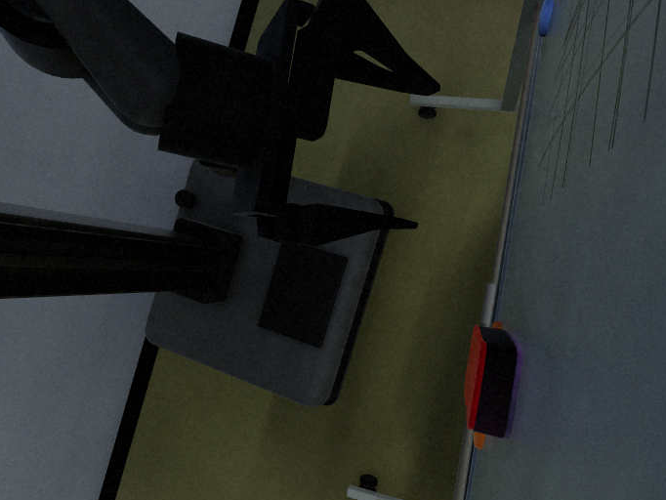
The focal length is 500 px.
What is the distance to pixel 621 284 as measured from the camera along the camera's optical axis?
0.424 feet

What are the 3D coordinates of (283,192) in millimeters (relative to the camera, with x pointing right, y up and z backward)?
(-28, 32, -281)

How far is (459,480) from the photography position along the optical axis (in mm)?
659

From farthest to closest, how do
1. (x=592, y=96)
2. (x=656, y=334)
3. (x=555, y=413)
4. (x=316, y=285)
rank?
(x=316, y=285)
(x=592, y=96)
(x=555, y=413)
(x=656, y=334)

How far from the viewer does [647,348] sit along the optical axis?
0.106m

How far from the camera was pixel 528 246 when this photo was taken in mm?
310

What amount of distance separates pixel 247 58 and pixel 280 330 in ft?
2.861

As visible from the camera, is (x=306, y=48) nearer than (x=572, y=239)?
No

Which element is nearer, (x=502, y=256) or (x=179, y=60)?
(x=179, y=60)

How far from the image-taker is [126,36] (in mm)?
202

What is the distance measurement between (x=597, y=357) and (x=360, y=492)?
111.6cm

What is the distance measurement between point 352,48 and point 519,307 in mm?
181

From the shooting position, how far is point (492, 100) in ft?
3.619

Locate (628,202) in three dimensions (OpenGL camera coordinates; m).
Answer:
(0.078, 0.012, -0.135)

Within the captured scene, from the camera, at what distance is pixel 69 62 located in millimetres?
224

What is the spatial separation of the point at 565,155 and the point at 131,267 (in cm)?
67.3

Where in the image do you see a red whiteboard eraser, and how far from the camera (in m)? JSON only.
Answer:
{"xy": [485, 408], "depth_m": 0.259}

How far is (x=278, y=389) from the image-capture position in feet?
3.512
